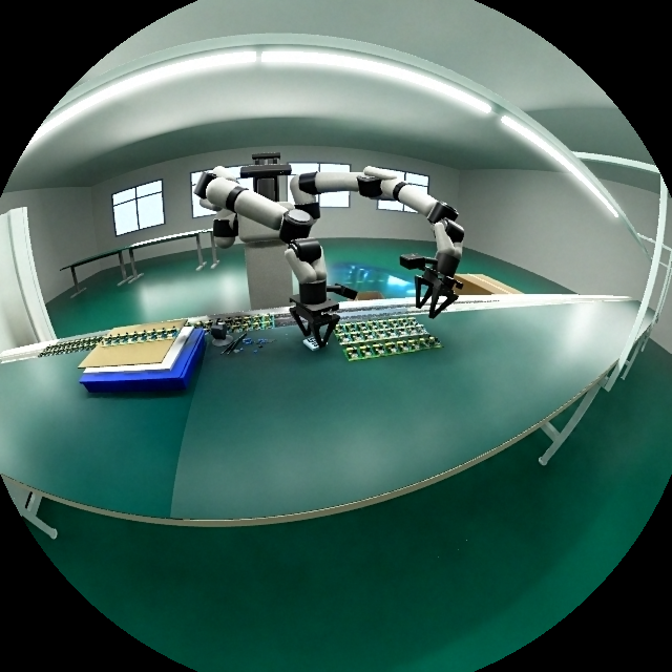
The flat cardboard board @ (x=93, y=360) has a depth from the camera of 15 inches.
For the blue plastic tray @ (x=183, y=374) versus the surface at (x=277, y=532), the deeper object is the surface at (x=277, y=532).
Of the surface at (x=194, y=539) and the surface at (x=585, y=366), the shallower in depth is the surface at (x=585, y=366).
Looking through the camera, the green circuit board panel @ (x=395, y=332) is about 24 inches away.
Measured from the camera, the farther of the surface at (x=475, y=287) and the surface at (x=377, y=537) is the surface at (x=475, y=287).
